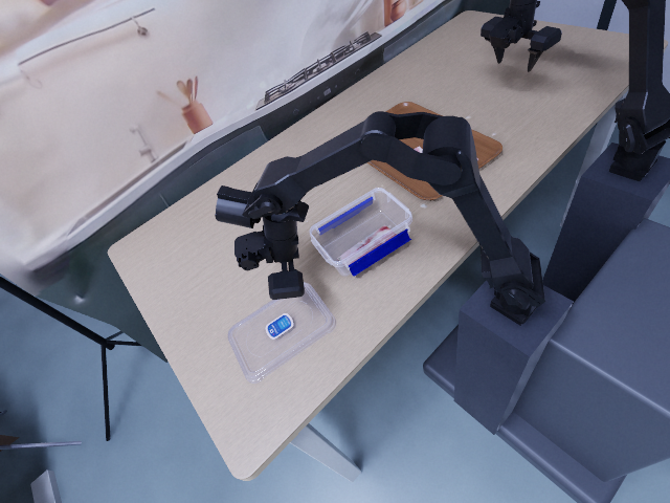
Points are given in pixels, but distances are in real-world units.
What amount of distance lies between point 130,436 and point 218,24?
5.043ft

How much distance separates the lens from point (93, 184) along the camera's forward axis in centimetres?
99.7

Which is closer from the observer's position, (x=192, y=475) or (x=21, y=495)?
(x=192, y=475)

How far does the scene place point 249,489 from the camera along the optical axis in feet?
4.14

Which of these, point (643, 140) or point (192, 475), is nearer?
point (643, 140)

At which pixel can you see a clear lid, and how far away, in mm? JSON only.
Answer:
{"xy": [306, 318], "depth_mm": 752}

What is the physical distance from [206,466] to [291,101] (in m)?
1.34

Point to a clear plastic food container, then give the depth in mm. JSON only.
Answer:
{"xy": [350, 218], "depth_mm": 867}

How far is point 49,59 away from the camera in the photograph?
0.81 metres

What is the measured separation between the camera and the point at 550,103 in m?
1.00

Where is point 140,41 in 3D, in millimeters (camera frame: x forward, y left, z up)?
(886, 472, 510)

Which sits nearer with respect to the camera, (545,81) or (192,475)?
(545,81)

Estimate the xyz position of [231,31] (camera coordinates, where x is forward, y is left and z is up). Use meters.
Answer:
(0.980, 0.277, 0.589)

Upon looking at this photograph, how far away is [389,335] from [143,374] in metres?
1.40

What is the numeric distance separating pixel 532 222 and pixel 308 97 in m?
1.14

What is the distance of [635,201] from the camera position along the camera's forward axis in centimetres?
77.2

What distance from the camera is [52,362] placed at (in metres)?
1.82

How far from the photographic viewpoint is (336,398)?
138.4cm

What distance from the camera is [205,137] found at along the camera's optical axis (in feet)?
3.80
